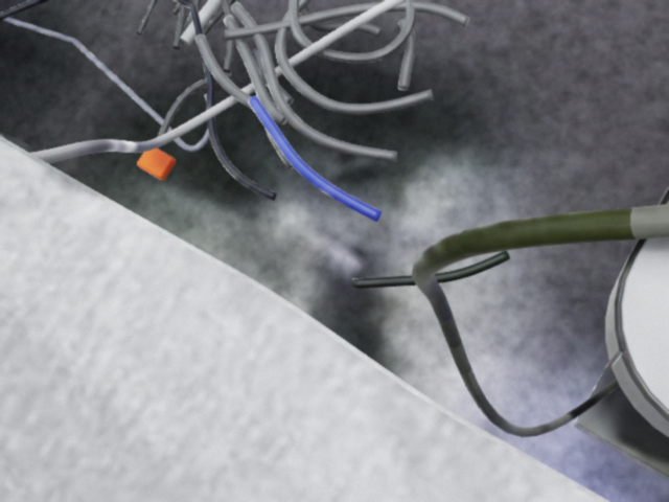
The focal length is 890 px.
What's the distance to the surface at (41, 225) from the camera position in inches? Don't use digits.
seven inches
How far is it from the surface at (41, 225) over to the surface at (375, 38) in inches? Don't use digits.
thirty-three inches
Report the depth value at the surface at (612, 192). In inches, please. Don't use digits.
thirty-five inches
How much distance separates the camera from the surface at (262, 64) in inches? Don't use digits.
twenty-six inches
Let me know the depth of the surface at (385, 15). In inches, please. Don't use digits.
thirty-nine inches
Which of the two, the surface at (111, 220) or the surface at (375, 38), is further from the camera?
the surface at (375, 38)
